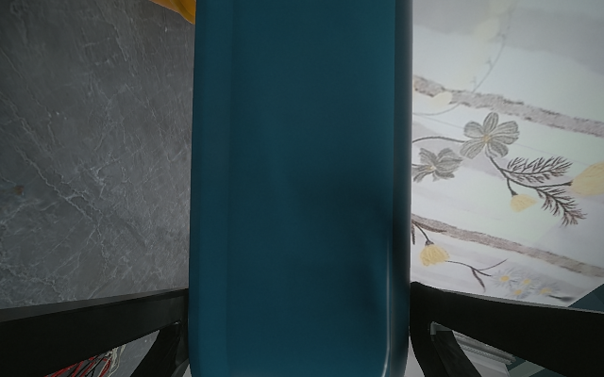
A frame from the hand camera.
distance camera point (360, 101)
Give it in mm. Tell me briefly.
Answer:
Relative to the camera, point (360, 101) sits at a depth of 71 mm.
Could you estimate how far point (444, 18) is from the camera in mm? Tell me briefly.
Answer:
Along the camera's viewing axis, point (444, 18) is 396 mm out.
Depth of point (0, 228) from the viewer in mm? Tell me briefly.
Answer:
The camera sees point (0, 228) at a depth of 176 mm.
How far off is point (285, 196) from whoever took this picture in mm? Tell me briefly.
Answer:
Point (285, 196) appears at a camera distance of 72 mm.
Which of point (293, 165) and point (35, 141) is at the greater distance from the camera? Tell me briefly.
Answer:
When point (293, 165) and point (35, 141) are compared by camera distance, the farther is point (35, 141).
